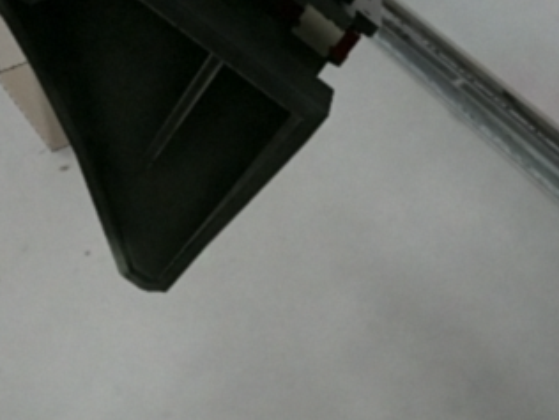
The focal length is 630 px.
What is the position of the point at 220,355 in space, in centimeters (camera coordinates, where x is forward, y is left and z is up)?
(30.5, 2.7, -6.9)

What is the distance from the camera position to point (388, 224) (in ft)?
1.078

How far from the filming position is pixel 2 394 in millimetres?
319

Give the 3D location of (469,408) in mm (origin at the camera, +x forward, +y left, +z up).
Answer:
(261, -82, -85)

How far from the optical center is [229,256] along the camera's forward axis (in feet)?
1.113

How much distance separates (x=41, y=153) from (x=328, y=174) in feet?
0.606

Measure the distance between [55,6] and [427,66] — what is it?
1.023 feet

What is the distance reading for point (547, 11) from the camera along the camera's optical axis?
1.308 ft

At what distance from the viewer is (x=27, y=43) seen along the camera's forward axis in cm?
13.6

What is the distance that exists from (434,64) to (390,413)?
24.0 centimetres

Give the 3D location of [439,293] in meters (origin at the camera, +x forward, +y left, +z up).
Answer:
(0.297, -0.078, -0.040)

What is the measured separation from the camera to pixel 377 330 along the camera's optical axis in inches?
11.55

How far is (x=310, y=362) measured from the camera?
292 millimetres

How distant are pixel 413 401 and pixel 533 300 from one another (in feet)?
0.245

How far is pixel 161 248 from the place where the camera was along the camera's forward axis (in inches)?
6.80

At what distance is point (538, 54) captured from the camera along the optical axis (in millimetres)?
376
